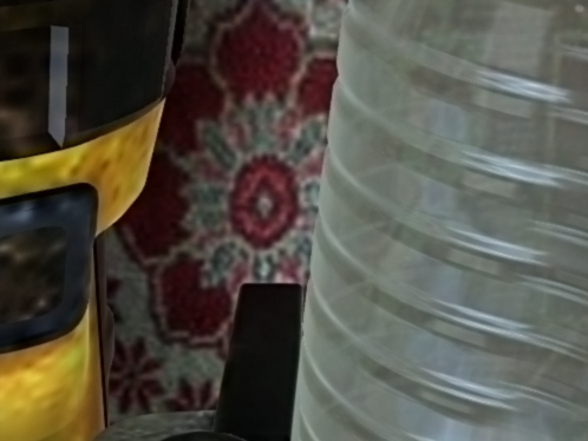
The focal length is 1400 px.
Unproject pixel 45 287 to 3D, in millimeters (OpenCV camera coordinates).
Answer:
(-31, 8, 179)

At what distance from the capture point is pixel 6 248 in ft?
0.564

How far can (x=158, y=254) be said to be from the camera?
0.791 feet

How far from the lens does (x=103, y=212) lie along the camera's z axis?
0.182 meters

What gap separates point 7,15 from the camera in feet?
0.506

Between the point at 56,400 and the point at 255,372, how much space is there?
0.208ft

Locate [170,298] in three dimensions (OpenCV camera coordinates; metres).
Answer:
(-0.021, 0.014, 0.245)

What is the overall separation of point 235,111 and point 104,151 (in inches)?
2.35

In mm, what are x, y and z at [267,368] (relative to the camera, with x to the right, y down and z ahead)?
(-3, 15, 138)

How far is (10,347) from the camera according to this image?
18.2 centimetres

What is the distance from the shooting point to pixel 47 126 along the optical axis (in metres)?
0.166

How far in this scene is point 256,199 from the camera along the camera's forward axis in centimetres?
23.8

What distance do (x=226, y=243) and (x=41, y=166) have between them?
7.5 centimetres

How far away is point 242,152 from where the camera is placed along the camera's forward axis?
0.769 ft

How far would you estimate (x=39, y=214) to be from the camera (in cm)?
17.1

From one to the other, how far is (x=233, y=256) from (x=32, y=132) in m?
0.080
